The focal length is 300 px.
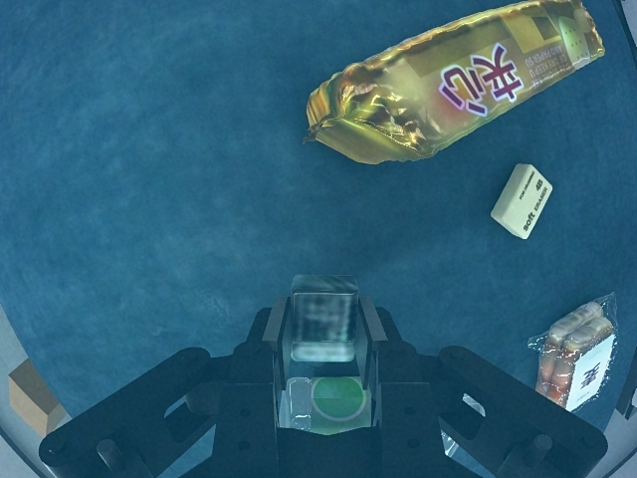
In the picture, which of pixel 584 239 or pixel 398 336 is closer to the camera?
pixel 398 336

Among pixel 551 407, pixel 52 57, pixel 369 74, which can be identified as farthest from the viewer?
pixel 52 57

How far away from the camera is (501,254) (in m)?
0.172

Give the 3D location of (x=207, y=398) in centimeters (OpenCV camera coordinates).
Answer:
(-3.3, 4.8, 7.6)

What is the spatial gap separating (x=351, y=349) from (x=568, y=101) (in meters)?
0.223

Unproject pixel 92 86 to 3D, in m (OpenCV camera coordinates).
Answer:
(-0.151, -0.102, 0.141)

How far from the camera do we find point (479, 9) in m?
0.132

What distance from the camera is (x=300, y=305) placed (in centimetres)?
11.5

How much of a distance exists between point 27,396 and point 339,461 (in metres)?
1.802

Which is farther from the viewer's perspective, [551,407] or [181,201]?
[181,201]

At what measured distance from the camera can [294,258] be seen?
171mm

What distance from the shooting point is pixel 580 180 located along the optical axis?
0.524 feet

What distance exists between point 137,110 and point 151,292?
117 mm

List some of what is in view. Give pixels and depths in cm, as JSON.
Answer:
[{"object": "bread", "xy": [570, 344], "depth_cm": 15.6}]

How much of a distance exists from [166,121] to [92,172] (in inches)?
2.62

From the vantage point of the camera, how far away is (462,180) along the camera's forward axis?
161 millimetres

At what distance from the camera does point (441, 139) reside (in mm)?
106

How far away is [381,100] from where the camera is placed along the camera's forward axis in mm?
100
